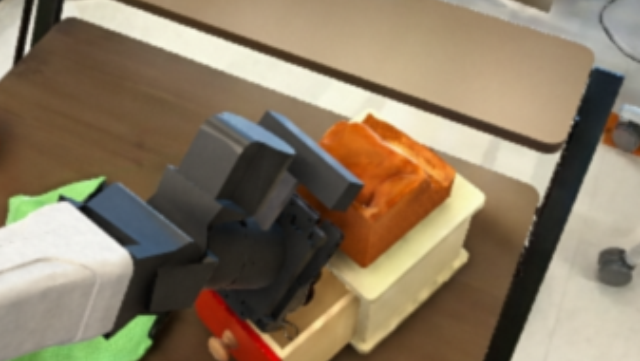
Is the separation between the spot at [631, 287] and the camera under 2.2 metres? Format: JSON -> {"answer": true}
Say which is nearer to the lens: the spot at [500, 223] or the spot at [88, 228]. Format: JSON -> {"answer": "spot at [88, 228]"}
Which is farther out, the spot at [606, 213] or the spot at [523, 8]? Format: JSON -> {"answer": "spot at [523, 8]"}
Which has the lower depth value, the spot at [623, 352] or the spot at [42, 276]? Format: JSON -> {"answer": "spot at [42, 276]"}
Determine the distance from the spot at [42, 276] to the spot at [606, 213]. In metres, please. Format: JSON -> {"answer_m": 1.50}
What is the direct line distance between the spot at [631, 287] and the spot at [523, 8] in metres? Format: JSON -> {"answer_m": 0.82}
